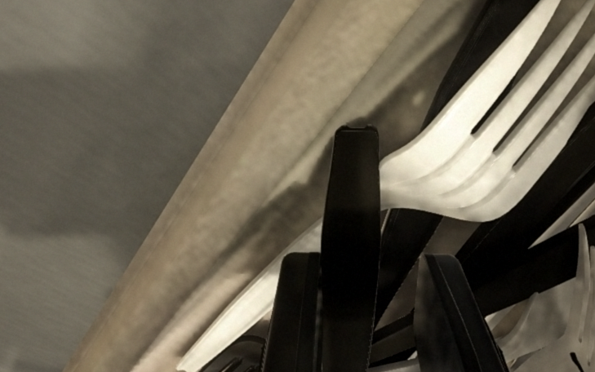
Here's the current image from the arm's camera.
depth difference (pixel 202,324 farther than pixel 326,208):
50 mm.
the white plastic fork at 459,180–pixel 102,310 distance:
57 mm.
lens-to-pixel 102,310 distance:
58 mm.
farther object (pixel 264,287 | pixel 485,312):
Pixel 264,287.
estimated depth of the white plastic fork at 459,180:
71 mm.
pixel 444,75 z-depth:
79 mm.
